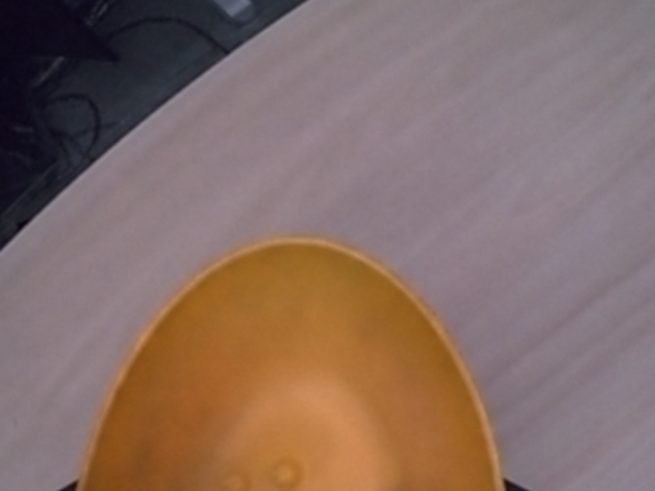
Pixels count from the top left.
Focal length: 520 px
> Give me the depth of the point at column 211, row 421. Tell me briefly.
Roughly 10.6 cm from the viewpoint.
> Next, the distance between the yellow bowl seen at column 206, row 401 and the point at column 258, row 318. Tell me briefly.
About 2.1 cm.
> Say which is more distant from the camera: the point at column 258, row 318 or the point at column 374, row 9. Answer in a sentence.
The point at column 374, row 9 is further away.
